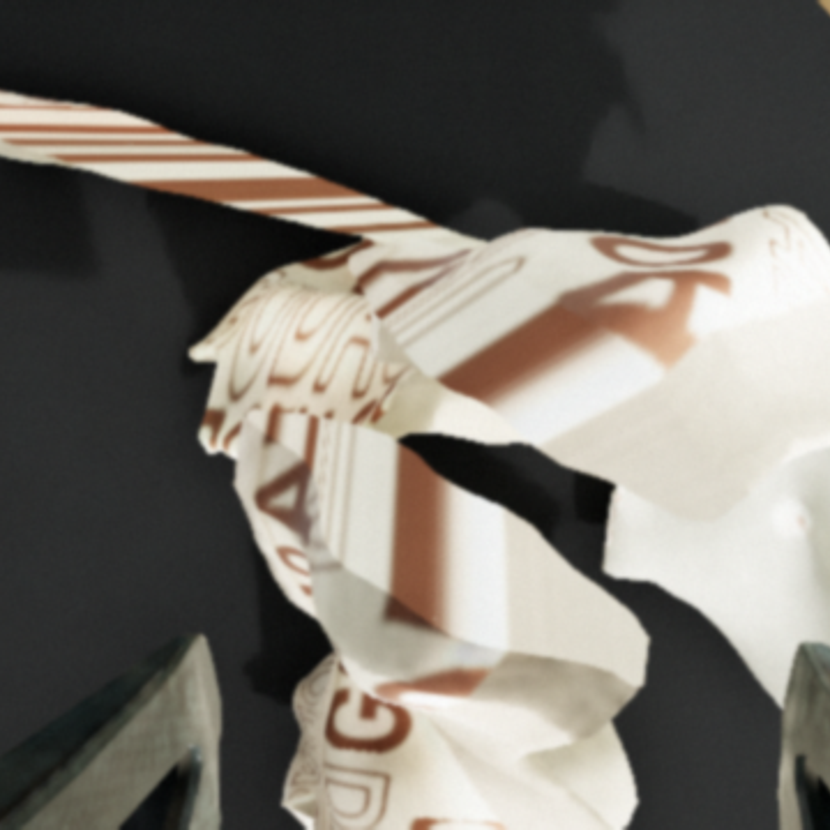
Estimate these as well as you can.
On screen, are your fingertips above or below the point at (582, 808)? The fingertips appear above the point at (582, 808) in the photo.
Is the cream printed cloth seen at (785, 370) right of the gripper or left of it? Should be right.
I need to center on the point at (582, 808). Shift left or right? Right, judging by the image.
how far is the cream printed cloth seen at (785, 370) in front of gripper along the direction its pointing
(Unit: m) Close to 0.014 m.
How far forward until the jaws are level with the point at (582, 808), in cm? The point at (582, 808) is 0.7 cm ahead.
